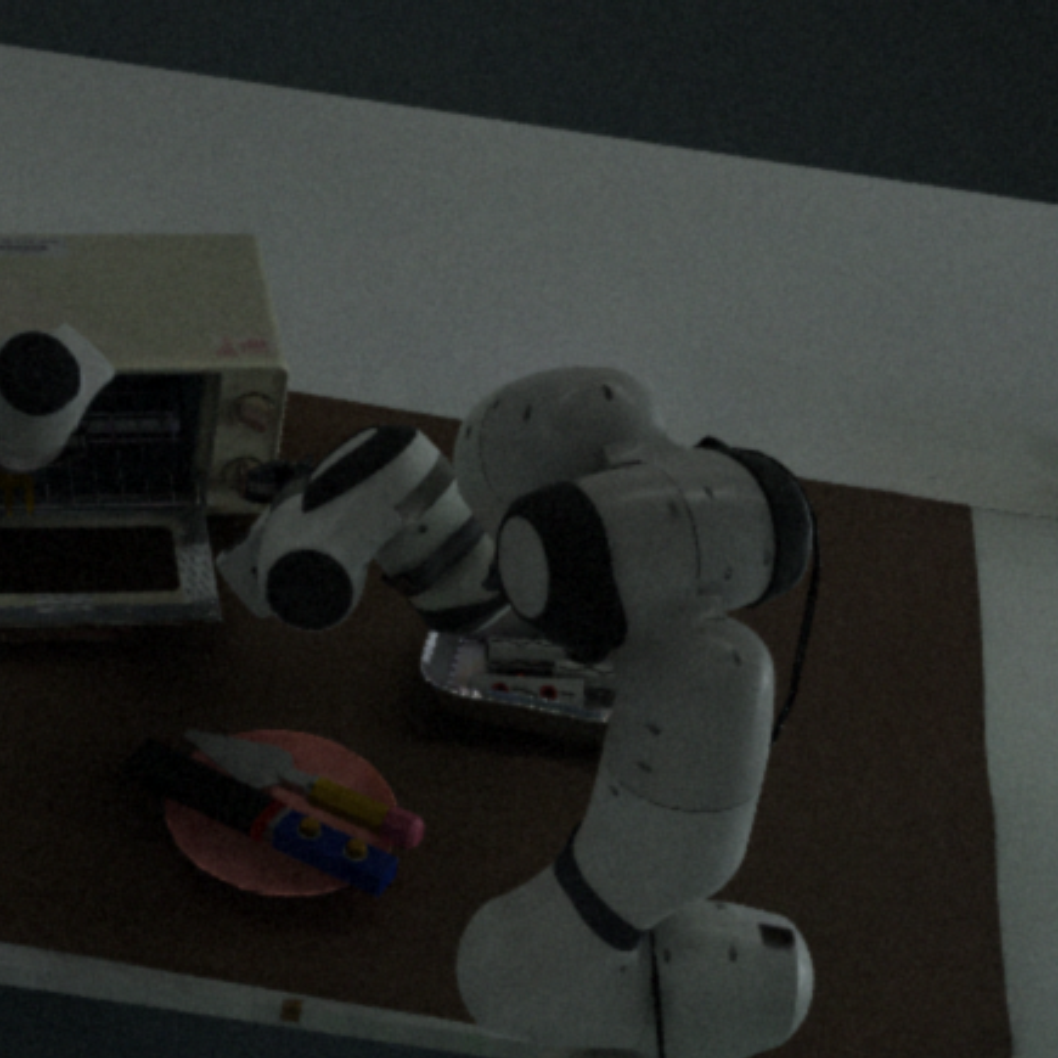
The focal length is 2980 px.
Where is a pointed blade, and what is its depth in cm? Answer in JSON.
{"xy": [256, 757], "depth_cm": 254.3}
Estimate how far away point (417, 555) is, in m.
2.332
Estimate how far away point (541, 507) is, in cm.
194.9
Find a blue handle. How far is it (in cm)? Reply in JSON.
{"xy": [329, 852], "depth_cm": 244.5}
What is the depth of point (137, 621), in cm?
265.5
